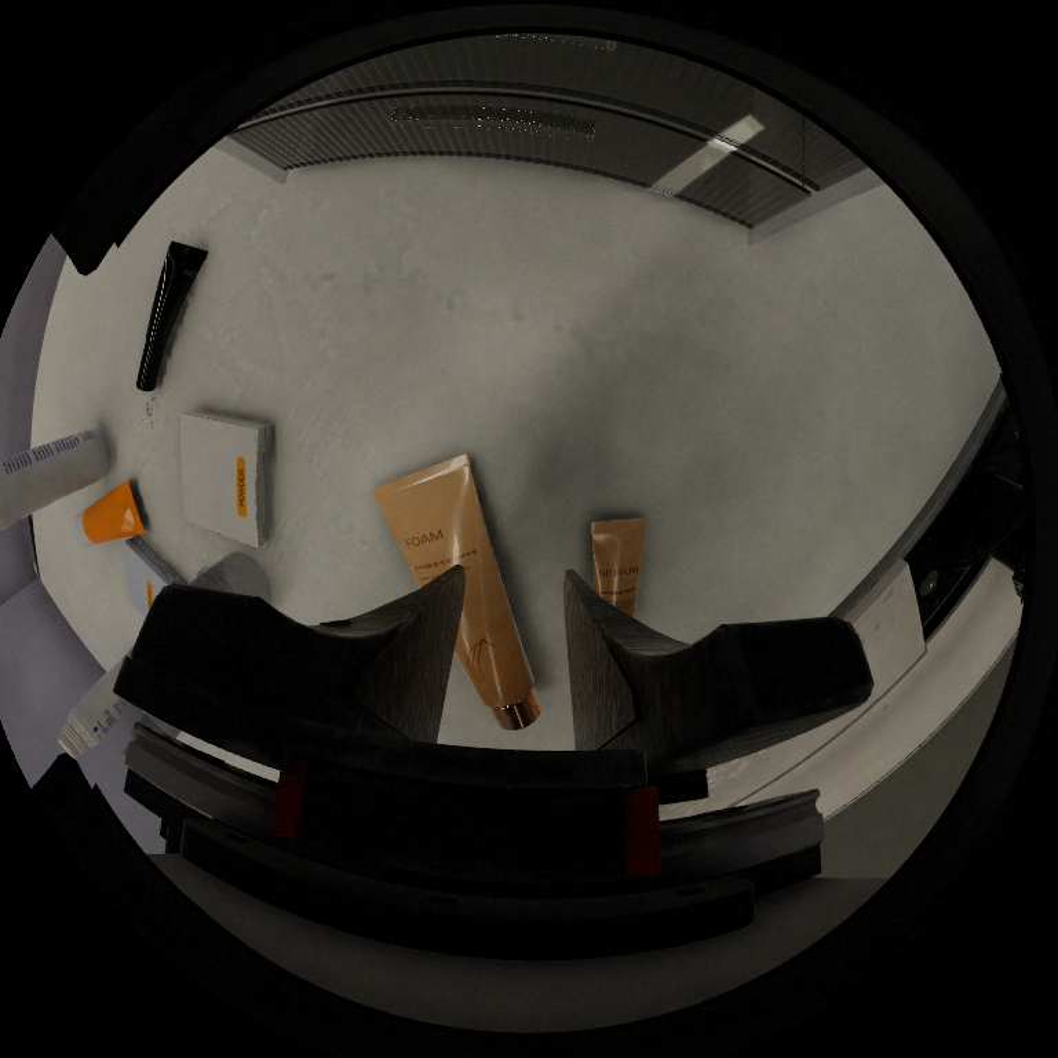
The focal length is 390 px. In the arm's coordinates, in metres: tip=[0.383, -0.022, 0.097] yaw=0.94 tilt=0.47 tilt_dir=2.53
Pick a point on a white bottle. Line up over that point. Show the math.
White bottle: at (98, 453)
Going straight down, the gripper lands at: (519, 514)
Offset right in the picture ≈ -0.331 m
Offset up in the picture ≈ 0.046 m
Picture right, in the arm's axes = (cos(yaw), sin(yaw)) = (cos(0.94), sin(0.94)) = (0.590, 0.808)
Picture up, in the arm's axes = (-sin(yaw), cos(yaw)) = (-0.808, 0.590)
Move = offset right × picture right + offset up × picture up = -0.331 × (0.590, 0.808) + 0.046 × (-0.808, 0.590) = (-0.232, -0.240) m
Goal = tip + move = (0.383, -0.022) + (-0.232, -0.240) = (0.151, -0.262) m
Length of the move = √((-0.232)² + (-0.240)²) = 0.334 m
Lined up to begin with (within 0.02 m)? 0.334 ≥ 0.02, so no
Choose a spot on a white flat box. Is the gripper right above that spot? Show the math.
White flat box: at (216, 484)
Going straight down, the gripper lands at: (519, 514)
Offset right in the picture ≈ -0.174 m
Offset up in the picture ≈ 0.018 m
Picture right, in the arm's axes = (cos(yaw), sin(yaw)) = (cos(0.94), sin(0.94)) = (0.590, 0.808)
Picture up, in the arm's axes = (-sin(yaw), cos(yaw)) = (-0.808, 0.590)
Move = offset right × picture right + offset up × picture up = -0.174 × (0.590, 0.808) + 0.018 × (-0.808, 0.590) = (-0.117, -0.130) m
Goal = tip + move = (0.383, -0.022) + (-0.117, -0.130) = (0.266, -0.152) m
Length of the move = √((-0.117)² + (-0.130)²) = 0.175 m
Lined up (within 0.02 m)? 0.175 ≥ 0.02, so no
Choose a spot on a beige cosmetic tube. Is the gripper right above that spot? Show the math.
Beige cosmetic tube: at (440, 536)
Going straight down, the gripper lands at: (519, 514)
Offset right in the picture ≈ -0.037 m
Offset up in the picture ≈ -0.007 m
Picture right, in the arm's axes = (cos(yaw), sin(yaw)) = (cos(0.94), sin(0.94)) = (0.590, 0.808)
Picture up, in the arm's axes = (-sin(yaw), cos(yaw)) = (-0.808, 0.590)
Move = offset right × picture right + offset up × picture up = -0.037 × (0.590, 0.808) + (-0.007) × (-0.808, 0.590) = (-0.016, -0.034) m
Goal = tip + move = (0.383, -0.022) + (-0.016, -0.034) = (0.367, -0.056) m
Length of the move = √((-0.016)² + (-0.034)²) = 0.038 m
Lined up (within 0.02 m)? 0.038 ≥ 0.02, so no
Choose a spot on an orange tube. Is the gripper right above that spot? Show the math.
Orange tube: at (98, 521)
Going straight down, the gripper lands at: (519, 514)
Offset right in the picture ≈ -0.344 m
Offset up in the picture ≈ -0.007 m
Picture right, in the arm's axes = (cos(yaw), sin(yaw)) = (cos(0.94), sin(0.94)) = (0.590, 0.808)
Picture up, in the arm's axes = (-sin(yaw), cos(yaw)) = (-0.808, 0.590)
Move = offset right × picture right + offset up × picture up = -0.344 × (0.590, 0.808) + (-0.007) × (-0.808, 0.590) = (-0.197, -0.282) m
Goal = tip + move = (0.383, -0.022) + (-0.197, -0.282) = (0.186, -0.304) m
Length of the move = √((-0.197)² + (-0.282)²) = 0.344 m
Lined up (within 0.02 m)? 0.344 ≥ 0.02, so no
